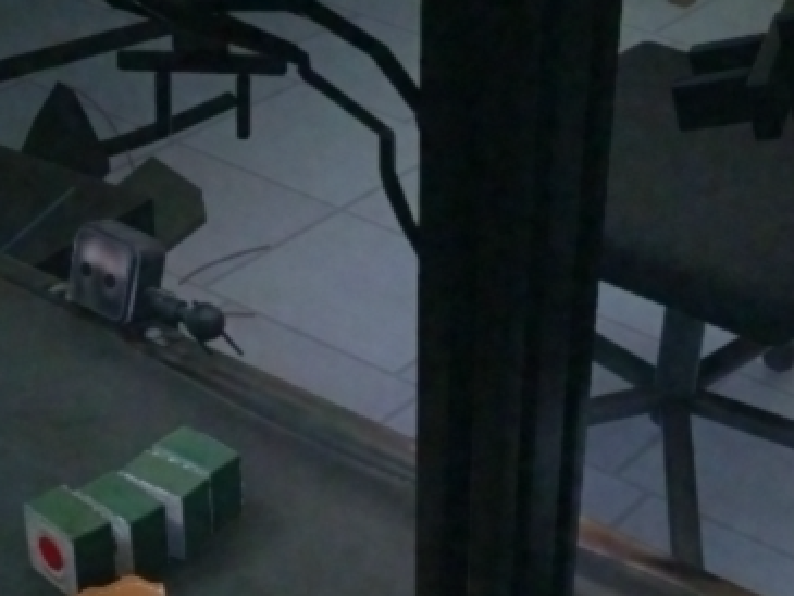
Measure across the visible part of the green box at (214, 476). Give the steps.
Actual size ≈ 5.0 cm
Edge pixels: (178, 428), (241, 513)
Size in the image = √((241 - 178)² + (513 - 428)²) = 106 px
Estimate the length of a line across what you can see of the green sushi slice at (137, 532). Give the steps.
Actual size ≈ 5.1 cm
Edge pixels: (106, 472), (158, 571)
Size in the image = √((158 - 106)² + (571 - 472)²) = 112 px
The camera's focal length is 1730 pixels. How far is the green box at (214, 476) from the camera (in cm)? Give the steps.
Distance from the camera = focal length · actual size / size in the image = 1730 · 5.0 / 106 = 81.6 cm
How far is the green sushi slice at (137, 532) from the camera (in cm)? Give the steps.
Distance from the camera = focal length · actual size / size in the image = 1730 · 5.1 / 112 = 78.8 cm
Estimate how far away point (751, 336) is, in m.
1.694
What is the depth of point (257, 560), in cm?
80.2
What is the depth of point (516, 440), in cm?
33.4
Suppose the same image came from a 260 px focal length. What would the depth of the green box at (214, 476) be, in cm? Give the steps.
Distance from the camera = focal length · actual size / size in the image = 260 · 5.0 / 106 = 12.3 cm
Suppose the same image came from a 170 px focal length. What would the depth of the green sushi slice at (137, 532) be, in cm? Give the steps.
Distance from the camera = focal length · actual size / size in the image = 170 · 5.1 / 112 = 7.7 cm
